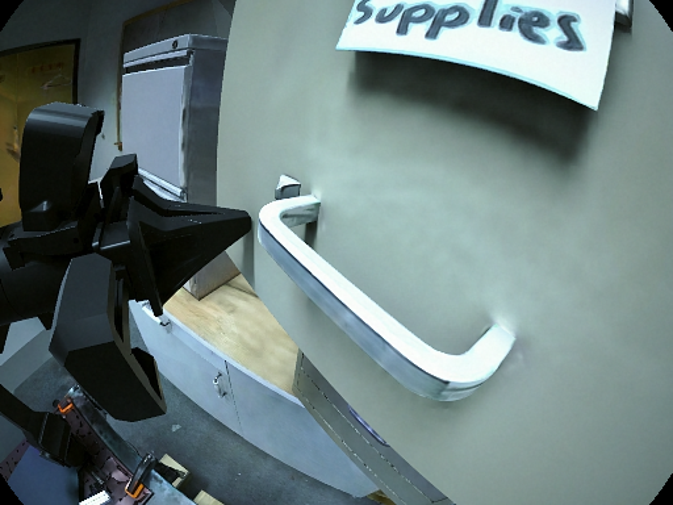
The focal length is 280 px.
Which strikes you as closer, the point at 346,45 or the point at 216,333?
the point at 346,45

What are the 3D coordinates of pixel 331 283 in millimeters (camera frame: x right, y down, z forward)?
(-1, 8, 69)

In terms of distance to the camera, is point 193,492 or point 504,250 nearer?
point 504,250

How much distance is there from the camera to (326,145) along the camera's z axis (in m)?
0.101

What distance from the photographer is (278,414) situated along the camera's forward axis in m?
0.705

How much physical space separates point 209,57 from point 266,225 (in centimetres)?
56.5

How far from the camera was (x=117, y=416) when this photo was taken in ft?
0.227

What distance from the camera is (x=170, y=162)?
0.517 meters

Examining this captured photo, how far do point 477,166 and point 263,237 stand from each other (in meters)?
0.068

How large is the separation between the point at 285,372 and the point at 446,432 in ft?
1.924

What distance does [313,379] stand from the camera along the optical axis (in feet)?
1.539

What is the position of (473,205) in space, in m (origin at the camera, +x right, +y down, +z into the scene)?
(0.036, -0.012, 0.065)

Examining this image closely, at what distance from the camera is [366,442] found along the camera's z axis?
15.35 inches

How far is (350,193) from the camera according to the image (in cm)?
9.8

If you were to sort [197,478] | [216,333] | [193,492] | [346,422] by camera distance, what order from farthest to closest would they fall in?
[197,478] → [193,492] → [216,333] → [346,422]

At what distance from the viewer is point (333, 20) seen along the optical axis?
80 mm

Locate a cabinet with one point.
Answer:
(176, 364)

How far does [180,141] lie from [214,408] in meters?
1.061
